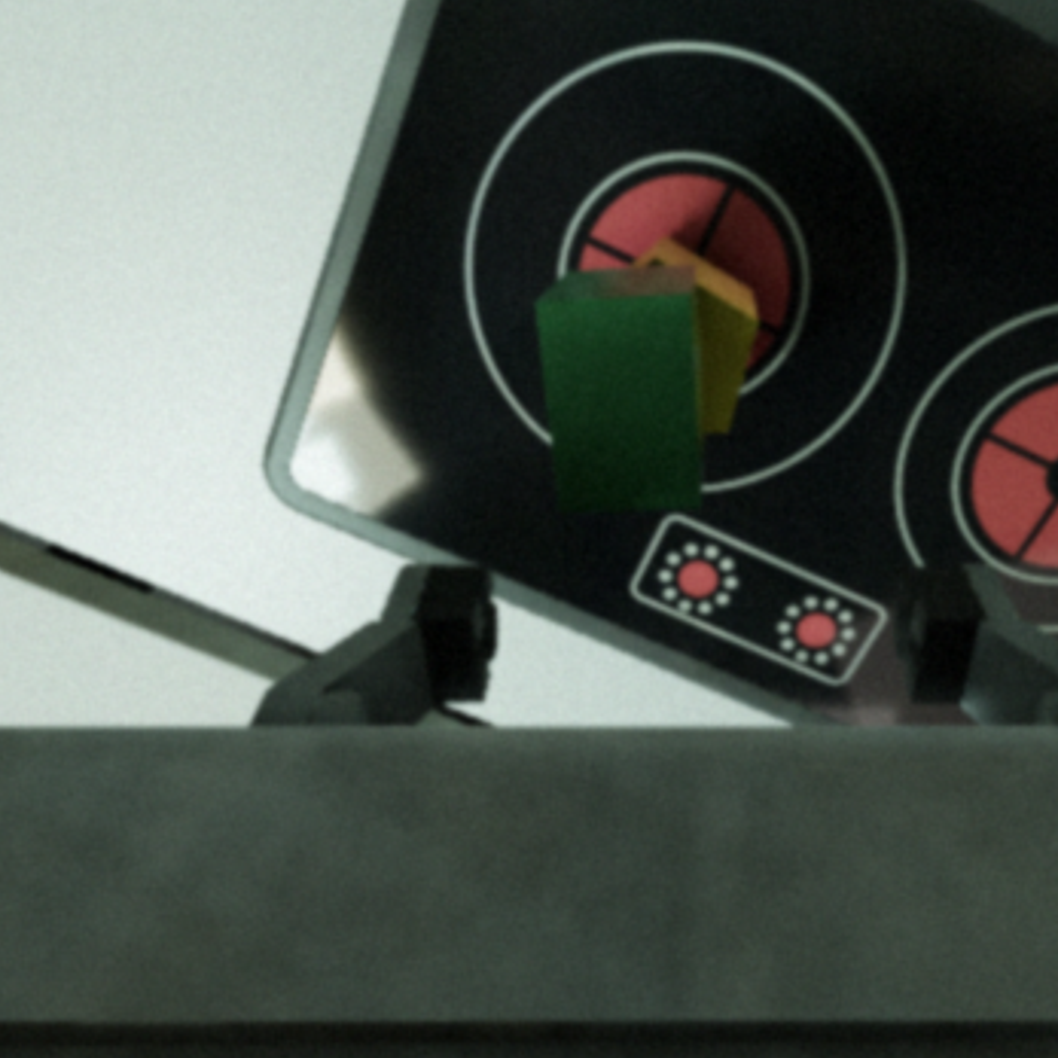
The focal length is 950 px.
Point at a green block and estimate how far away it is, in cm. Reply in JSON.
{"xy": [626, 336], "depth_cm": 16.2}
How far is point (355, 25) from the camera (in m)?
0.217
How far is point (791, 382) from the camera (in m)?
0.241
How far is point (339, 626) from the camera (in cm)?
27.8
